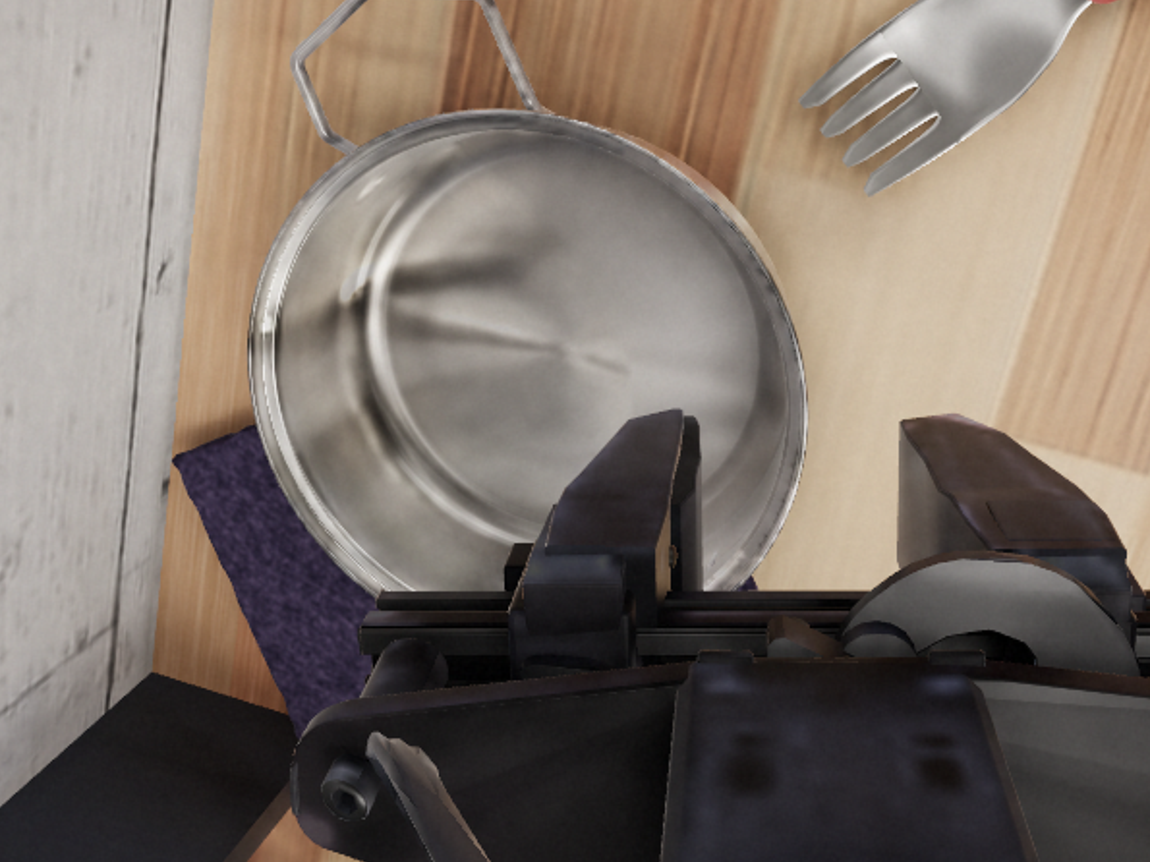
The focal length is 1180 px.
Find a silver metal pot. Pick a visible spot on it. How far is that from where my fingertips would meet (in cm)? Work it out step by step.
Where the fingertips would meet: pixel (800, 472), depth: about 17.7 cm
Silver metal pot: pixel (383, 393), depth: about 24.5 cm
Ahead = object depth - fingertip depth = 24.5 - 17.7 = 6.8 cm
Right of the fingertips: about -8.4 cm
Down from the fingertips: about -0.5 cm
Total distance = sqrt(ahead^2 + right^2 + down^2) = sqrt(6.8^2 + (-8.4)^2 + (-0.5)^2) = 10.8 cm
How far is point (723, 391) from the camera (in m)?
0.234
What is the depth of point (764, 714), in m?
0.103
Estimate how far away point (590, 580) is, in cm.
12.1
